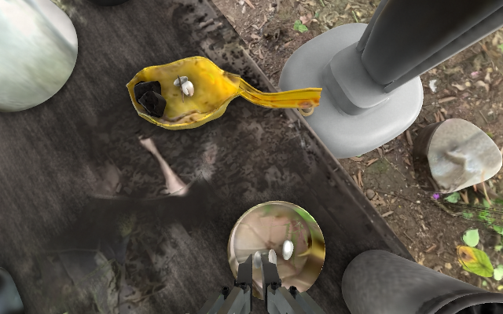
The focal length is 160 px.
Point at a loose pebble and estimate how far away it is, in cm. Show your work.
Pixel: (288, 252)
Edges: (287, 239), (287, 259)
Span in the image = 259 − 239 = 20 px
Physical span ≈ 2.3 cm
Depth = focal length × physical span / span in the image = 160 × 2.3 / 20 = 18.4 cm
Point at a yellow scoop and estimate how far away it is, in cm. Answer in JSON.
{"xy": [207, 75], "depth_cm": 21.9}
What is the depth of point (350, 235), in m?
0.21
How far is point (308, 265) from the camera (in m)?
0.20
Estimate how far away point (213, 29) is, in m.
0.24
